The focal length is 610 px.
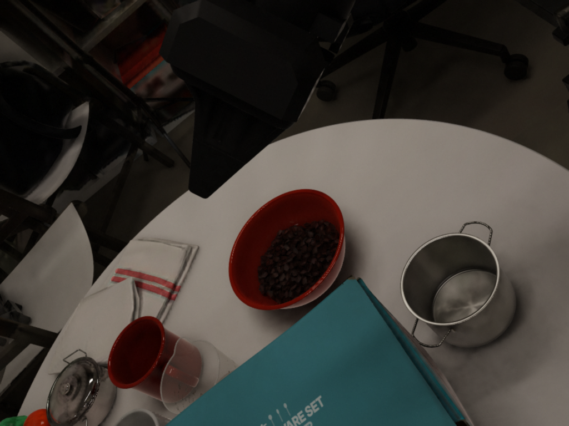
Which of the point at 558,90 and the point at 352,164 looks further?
the point at 558,90

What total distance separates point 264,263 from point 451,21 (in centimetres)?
148.5

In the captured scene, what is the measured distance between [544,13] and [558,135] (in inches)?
41.11

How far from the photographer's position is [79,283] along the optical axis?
165.2 cm

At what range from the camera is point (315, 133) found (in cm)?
89.4

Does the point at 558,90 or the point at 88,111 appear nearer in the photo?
the point at 558,90

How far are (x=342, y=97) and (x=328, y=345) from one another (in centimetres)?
168.1

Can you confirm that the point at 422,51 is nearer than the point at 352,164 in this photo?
No

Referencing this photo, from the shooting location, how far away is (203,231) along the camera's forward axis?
91.8cm

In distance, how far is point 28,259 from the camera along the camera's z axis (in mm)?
1859

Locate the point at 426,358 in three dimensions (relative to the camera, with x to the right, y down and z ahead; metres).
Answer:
(0.112, 0.115, 0.485)

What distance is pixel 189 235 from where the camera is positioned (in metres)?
0.931

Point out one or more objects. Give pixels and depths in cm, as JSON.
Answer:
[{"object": "red bowl", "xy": [307, 202], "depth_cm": 77.0}, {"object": "domed steel lid", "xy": [78, 396], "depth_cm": 80.8}, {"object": "steel pot", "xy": [462, 290], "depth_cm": 63.4}]

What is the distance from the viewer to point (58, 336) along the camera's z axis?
38.61 inches

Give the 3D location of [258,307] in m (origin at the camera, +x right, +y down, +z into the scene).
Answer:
(-0.029, 0.107, 0.699)

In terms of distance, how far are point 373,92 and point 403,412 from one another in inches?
66.09

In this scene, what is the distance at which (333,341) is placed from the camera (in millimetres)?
478

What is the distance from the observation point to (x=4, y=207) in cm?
190.6
